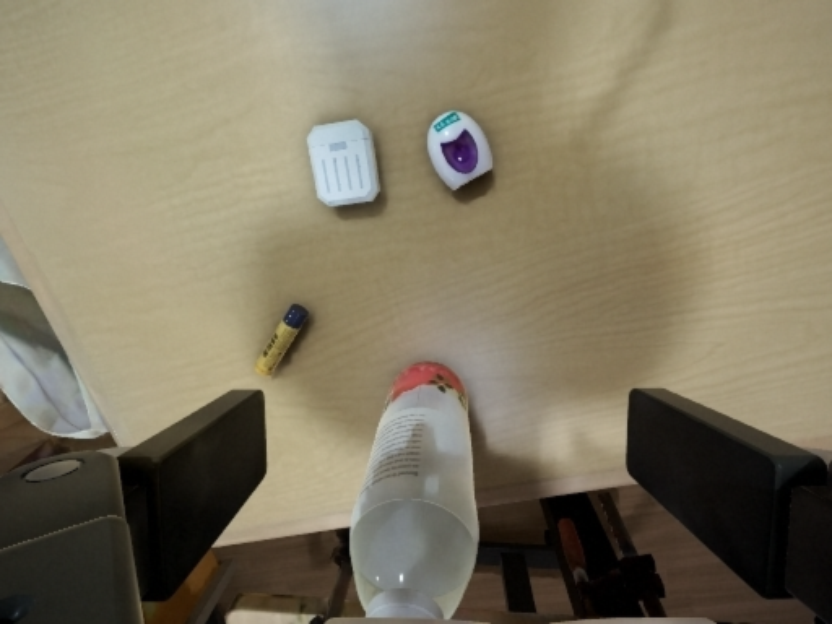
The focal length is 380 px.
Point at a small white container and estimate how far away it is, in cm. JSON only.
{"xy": [470, 153], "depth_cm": 25.1}
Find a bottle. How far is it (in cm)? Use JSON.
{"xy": [424, 532], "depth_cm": 16.2}
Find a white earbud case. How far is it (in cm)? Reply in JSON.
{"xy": [353, 158], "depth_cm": 25.8}
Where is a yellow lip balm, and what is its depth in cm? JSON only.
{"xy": [270, 359], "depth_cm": 31.4}
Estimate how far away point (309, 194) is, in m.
0.289
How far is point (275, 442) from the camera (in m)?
0.357
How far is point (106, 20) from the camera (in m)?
0.266
